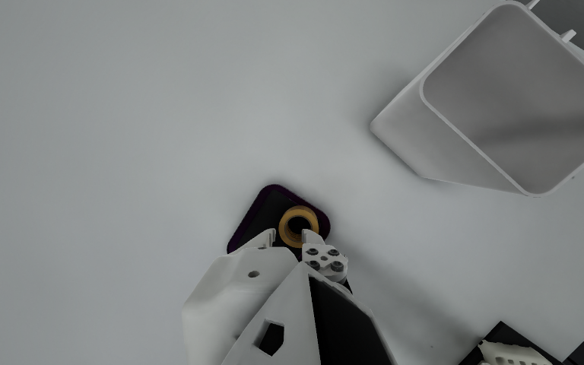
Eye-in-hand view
> Which is nearer to the camera, would you say: point (46, 242) or the white container @ (452, 109)?
white container @ (452, 109)
> Give the depth of point (383, 283) relative to the camera. Report lengths in centimetres. Just the number.
21.5
> Distance of point (217, 201) from camera < 34 centimetres?
Yes.
> Please compare point (55, 151) and the yellow tape @ (284, 228) and say which is nearer to the camera.
yellow tape @ (284, 228)
> Of point (534, 188) and point (426, 185), which one is farther from the camera?
point (426, 185)
> How far from the camera would you say point (341, 87) is in centimetres? Just the number.
20.0
> Distance between the yellow tape @ (284, 228) and point (217, 201) please
Report lengths in centimetres. Just the number.
8.9
